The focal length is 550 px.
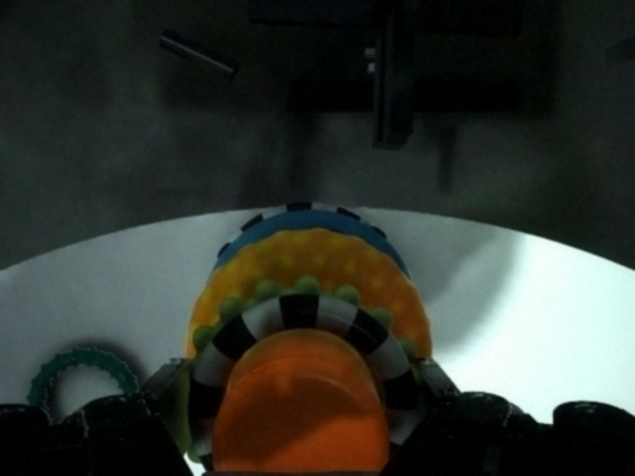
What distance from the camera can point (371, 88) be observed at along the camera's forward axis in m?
1.262

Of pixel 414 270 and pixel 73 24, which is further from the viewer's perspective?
pixel 73 24

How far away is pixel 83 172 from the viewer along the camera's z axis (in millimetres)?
1299

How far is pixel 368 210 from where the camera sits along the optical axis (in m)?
0.304

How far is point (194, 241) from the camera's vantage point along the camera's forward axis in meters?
0.304

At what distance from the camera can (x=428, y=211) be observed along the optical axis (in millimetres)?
1312

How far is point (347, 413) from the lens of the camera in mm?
117

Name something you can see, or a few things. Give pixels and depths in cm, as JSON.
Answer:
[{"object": "dark green ring", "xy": [101, 361], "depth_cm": 29.5}, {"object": "striped ring", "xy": [201, 408], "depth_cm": 13.7}]

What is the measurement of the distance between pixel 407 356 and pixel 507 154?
4.139ft

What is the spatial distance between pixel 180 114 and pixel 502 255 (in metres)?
1.119

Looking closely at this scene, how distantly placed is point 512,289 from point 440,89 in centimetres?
104.1

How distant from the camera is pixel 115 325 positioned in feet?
1.003

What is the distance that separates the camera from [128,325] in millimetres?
306

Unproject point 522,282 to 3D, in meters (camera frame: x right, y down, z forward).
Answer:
(0.115, 0.025, 0.307)

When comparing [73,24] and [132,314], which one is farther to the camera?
[73,24]

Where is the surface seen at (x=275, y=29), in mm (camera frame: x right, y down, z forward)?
(-98, -492, 1288)

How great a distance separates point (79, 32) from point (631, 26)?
4.274ft

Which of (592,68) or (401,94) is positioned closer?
(401,94)
